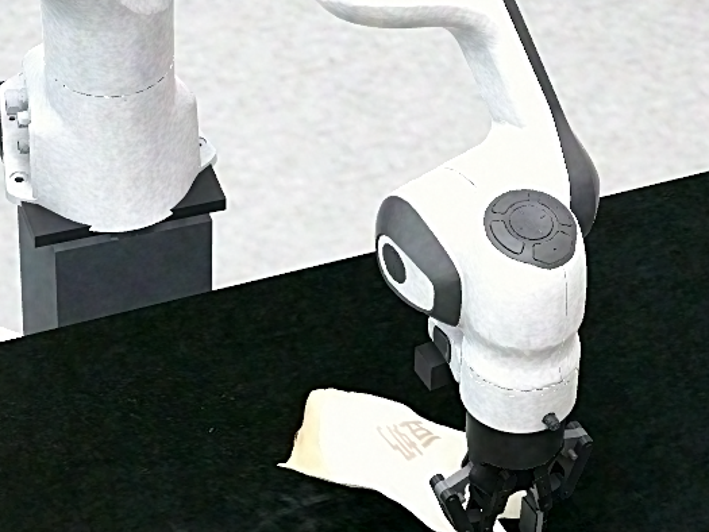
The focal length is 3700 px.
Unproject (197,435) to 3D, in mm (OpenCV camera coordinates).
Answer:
(-127, 137, 3005)

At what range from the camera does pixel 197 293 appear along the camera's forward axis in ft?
10.650

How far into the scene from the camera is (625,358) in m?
3.082

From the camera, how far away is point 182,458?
9.796ft

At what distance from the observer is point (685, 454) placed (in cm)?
300.5

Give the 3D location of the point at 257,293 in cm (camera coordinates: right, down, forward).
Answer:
(-8.2, 2.3, 312.5)

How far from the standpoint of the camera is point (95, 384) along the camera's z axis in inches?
119.80

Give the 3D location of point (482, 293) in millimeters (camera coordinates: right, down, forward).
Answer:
(93, 20, 2682)

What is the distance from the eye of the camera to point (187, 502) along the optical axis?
295.1 cm

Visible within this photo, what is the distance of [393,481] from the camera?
9.661 feet

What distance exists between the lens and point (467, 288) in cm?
270.0

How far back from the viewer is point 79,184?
3.146 m
